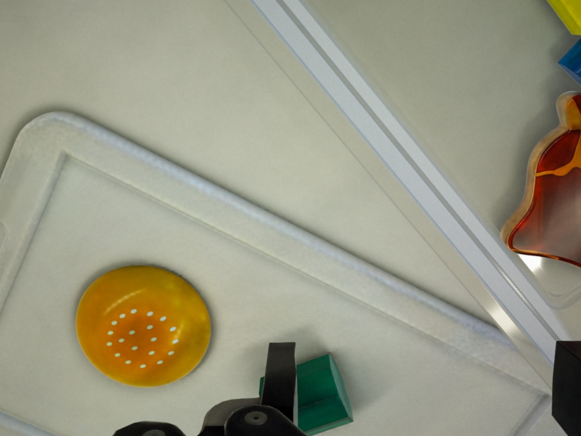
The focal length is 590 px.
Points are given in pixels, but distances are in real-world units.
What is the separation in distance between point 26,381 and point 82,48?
188 millimetres

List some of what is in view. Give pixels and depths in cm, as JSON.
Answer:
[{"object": "orange toy", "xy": [164, 321], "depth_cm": 30.2}]

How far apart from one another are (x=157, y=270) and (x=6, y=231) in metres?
0.08

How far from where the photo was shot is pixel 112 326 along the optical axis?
301mm

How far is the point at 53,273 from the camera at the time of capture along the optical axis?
1.025 feet

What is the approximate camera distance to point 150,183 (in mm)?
292

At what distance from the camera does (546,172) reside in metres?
0.28

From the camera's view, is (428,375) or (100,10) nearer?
(100,10)

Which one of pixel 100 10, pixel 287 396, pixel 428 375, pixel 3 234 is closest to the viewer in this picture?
pixel 287 396

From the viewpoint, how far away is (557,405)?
0.505 ft

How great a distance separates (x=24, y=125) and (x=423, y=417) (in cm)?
26.7

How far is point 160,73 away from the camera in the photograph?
0.29 m

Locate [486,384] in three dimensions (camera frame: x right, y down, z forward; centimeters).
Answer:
(11.0, 9.3, 33.4)

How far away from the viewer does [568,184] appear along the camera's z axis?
28.6 cm

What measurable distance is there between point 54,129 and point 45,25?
0.05m

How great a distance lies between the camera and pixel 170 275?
1.007 feet

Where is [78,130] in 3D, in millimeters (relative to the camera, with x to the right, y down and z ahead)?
(-102, -42, 284)

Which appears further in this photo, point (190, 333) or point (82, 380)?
point (82, 380)
